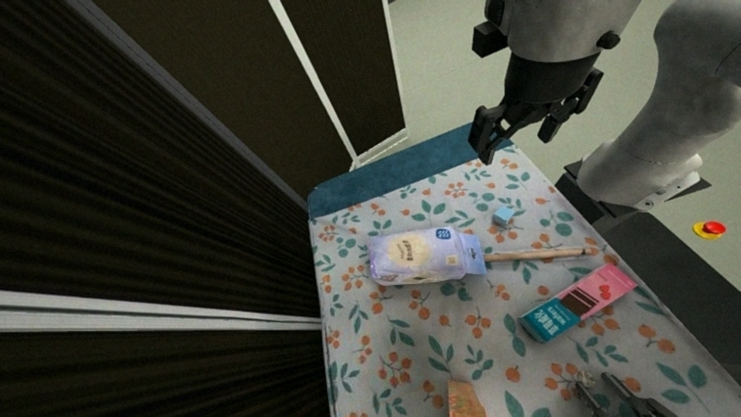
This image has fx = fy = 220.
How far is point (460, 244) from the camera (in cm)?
54.1
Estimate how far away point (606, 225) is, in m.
0.628
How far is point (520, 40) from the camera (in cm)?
20.1
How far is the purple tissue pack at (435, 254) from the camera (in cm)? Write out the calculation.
Real size ~ 27.9 cm
Endpoints: (370, 262), (481, 249)
Size in the image = sqrt((481 - 370)**2 + (262 - 249)**2) = 112 px
Distance from the camera = focal length * real size / size in the image = 220 * 27.9 / 112 = 54.8 cm
